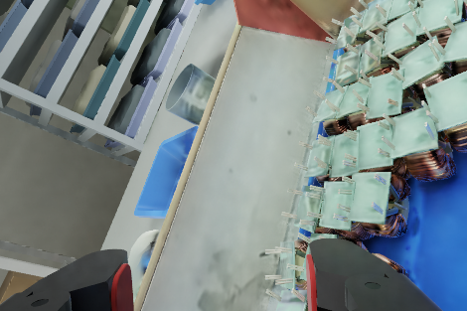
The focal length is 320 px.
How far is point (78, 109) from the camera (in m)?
1.68
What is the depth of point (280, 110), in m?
0.34
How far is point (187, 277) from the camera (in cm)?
26.0
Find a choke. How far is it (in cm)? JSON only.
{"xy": [423, 140], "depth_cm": 19.7}
